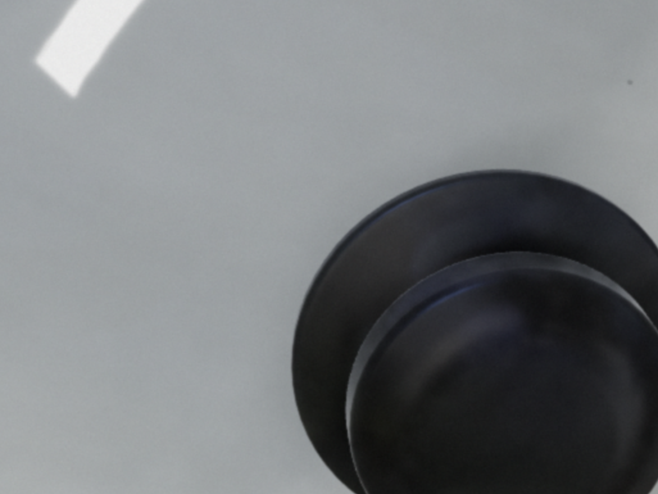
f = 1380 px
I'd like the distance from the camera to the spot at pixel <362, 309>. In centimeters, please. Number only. 19.8
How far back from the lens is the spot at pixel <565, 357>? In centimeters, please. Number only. 18.0
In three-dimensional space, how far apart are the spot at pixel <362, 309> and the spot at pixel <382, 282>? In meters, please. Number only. 0.005
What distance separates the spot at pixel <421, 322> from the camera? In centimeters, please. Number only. 18.0
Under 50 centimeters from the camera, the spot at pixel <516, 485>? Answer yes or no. yes
